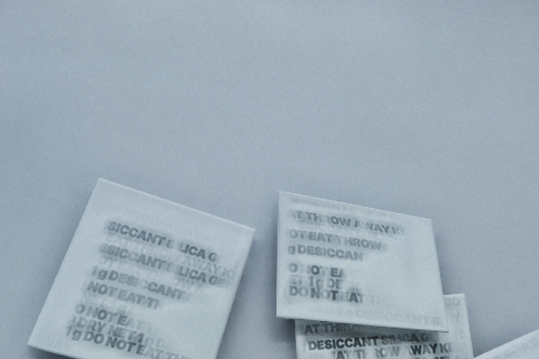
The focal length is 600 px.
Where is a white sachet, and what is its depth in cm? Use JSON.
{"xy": [164, 286], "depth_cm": 13.1}
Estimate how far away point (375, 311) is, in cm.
13.4
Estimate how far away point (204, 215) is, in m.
0.138
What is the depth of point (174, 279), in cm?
13.2
